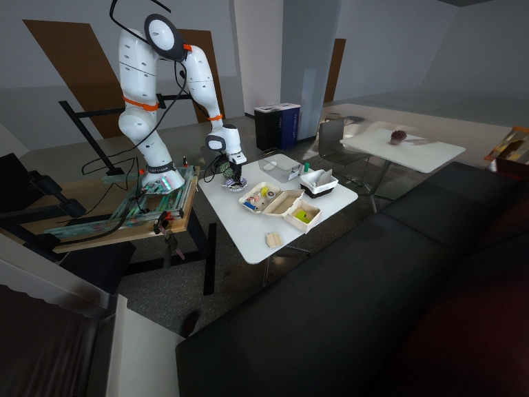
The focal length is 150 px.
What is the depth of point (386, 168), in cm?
161.6
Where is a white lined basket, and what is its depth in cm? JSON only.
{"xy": [305, 181], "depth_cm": 89.5}
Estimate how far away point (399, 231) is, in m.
1.018
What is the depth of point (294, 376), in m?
0.550
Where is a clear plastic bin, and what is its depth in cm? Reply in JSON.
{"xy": [284, 171], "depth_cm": 93.9}
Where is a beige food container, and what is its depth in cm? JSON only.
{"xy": [284, 205], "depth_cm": 79.9}
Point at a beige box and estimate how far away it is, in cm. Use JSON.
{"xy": [310, 209], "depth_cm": 79.9}
